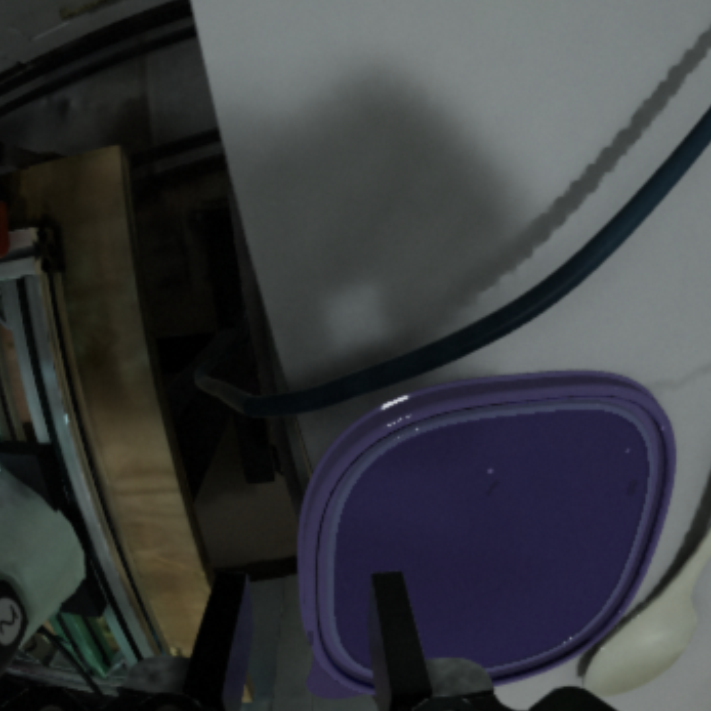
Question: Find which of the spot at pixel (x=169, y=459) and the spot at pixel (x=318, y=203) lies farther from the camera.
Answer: spot at pixel (x=169, y=459)

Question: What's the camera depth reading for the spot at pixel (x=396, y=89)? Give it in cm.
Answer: 13.6

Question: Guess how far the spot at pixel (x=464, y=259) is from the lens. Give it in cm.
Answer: 15.2

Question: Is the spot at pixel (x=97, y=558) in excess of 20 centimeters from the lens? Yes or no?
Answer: Yes

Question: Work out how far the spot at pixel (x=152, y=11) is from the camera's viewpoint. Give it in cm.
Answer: 84.7

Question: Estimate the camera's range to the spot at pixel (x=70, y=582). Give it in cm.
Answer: 31.5

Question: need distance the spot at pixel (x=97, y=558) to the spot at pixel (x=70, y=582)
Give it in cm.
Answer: 4.8

